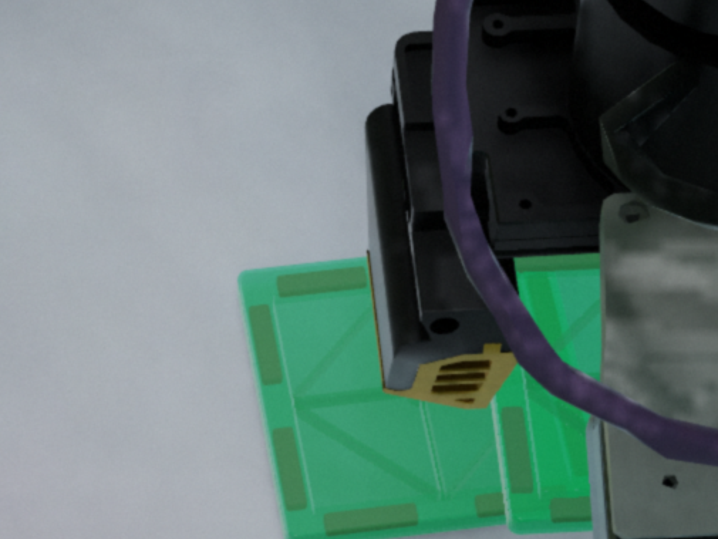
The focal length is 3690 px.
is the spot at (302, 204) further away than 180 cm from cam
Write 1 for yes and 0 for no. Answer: 0
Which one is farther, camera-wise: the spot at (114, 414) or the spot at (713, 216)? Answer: The spot at (114, 414).
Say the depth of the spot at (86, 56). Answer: Approximately 91.2 cm.
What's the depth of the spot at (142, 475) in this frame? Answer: Approximately 84.1 cm.
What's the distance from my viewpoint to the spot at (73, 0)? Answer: Approximately 92.3 cm.
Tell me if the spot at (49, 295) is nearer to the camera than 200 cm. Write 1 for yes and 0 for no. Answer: 1
